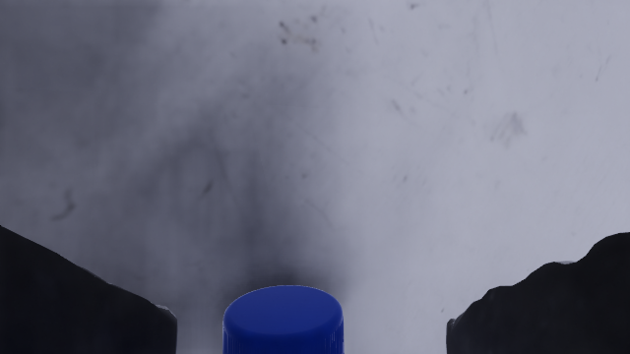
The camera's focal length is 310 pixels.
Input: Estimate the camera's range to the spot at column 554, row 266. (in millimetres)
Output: 40 mm.
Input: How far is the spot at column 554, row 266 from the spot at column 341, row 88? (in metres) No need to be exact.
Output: 0.09 m.
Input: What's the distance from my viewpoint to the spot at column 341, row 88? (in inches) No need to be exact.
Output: 4 in.
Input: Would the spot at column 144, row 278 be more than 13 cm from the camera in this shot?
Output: No.
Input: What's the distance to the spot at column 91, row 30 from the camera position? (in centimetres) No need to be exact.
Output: 9 cm.
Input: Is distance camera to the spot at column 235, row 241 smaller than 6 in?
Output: Yes.
